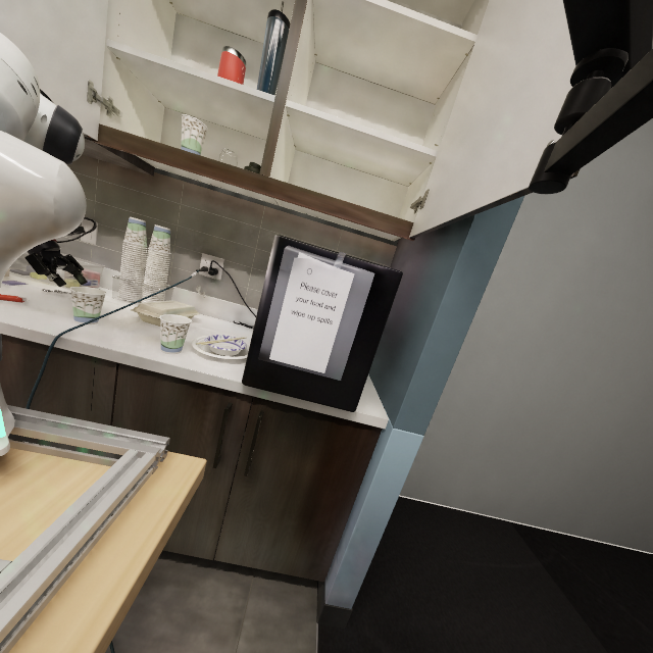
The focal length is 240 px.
3D dist the white patterned paper cup at 189,144 to the cabinet door at 308,476: 127.5cm
range to the cabinet door at 308,476: 83.8cm
the black microwave at 292,350 camera depth: 69.1cm
the black microwave at 292,350 / the point at 145,462 distance: 39.6cm
